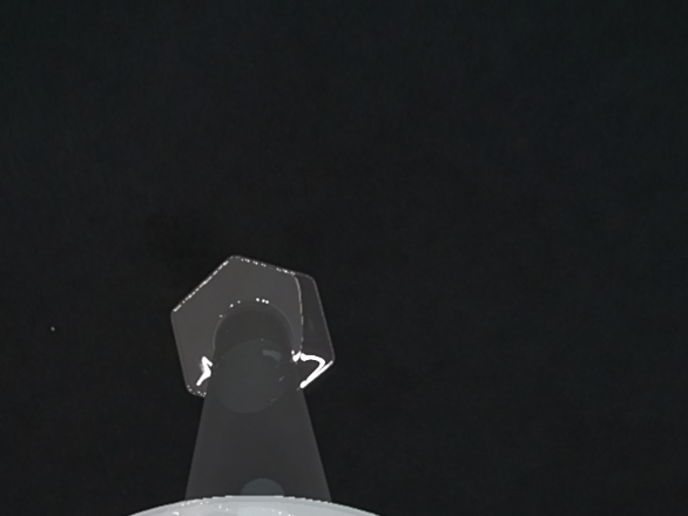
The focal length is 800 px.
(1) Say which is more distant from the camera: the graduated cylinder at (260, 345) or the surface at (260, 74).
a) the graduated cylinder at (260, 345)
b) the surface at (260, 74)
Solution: b) the surface at (260, 74)
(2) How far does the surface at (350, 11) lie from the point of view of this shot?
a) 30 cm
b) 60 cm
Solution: a) 30 cm
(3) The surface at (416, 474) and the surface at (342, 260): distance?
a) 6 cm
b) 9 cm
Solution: b) 9 cm
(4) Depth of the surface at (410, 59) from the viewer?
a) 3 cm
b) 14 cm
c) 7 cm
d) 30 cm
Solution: d) 30 cm
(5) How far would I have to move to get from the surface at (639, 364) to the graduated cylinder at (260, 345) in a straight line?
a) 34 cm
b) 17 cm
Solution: b) 17 cm
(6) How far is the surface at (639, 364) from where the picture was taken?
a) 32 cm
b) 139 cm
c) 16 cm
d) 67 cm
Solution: a) 32 cm
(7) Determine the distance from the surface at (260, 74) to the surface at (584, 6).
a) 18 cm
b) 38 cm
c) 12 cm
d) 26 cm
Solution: c) 12 cm
